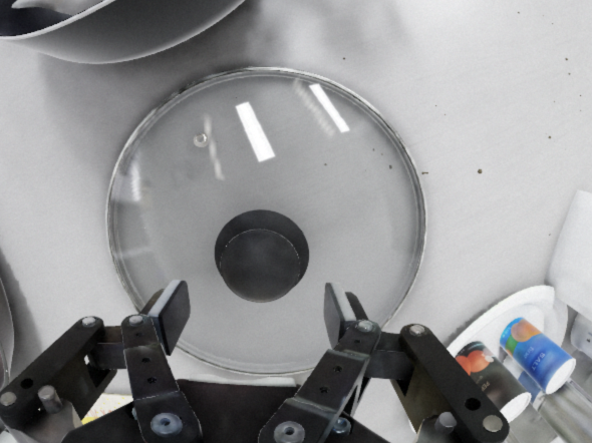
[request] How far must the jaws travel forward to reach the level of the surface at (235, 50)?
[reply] About 2.9 in
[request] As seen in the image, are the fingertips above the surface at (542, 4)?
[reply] No
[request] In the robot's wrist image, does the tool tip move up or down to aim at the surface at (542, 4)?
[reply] Up
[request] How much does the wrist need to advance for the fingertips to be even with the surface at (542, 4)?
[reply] About 2.8 in
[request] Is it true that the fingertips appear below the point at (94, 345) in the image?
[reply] No
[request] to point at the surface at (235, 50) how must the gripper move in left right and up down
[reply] 0.8 in left / 5.7 in up
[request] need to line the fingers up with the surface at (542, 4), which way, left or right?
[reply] Right
